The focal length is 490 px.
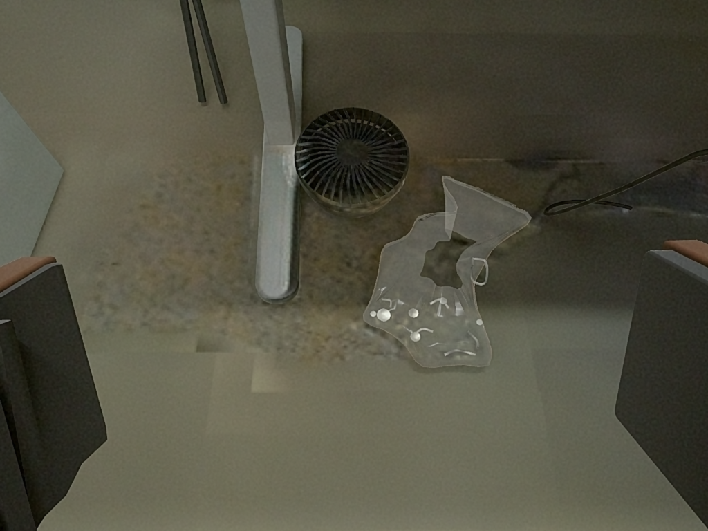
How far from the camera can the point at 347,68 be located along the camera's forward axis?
3.567 feet

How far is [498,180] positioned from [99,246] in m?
0.75

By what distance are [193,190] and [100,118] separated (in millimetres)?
280

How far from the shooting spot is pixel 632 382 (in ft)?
0.21

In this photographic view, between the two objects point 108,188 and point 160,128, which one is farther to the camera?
point 160,128

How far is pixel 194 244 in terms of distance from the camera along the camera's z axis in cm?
87.5

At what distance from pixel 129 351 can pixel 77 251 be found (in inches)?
8.79

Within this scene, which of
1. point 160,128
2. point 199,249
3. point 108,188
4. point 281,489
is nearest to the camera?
point 281,489

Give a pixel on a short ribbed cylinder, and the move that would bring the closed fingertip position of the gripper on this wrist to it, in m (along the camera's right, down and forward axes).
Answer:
(348,157), offset (-0.010, -0.200, 0.795)

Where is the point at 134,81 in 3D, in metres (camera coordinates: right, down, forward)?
(-0.475, -0.399, 1.056)

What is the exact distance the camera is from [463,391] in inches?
30.07

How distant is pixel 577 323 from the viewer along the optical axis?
0.82 metres

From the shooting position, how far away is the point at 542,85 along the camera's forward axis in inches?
42.30

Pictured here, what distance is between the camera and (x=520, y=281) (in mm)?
854

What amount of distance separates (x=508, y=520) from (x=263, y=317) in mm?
474

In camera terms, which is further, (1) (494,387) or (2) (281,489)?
(1) (494,387)

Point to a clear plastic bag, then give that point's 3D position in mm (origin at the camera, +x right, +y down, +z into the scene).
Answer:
(452, 314), at (156, 77, 772)

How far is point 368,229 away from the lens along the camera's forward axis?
0.90 meters

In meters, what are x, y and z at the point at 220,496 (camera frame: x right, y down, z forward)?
(-0.189, 0.327, 0.689)
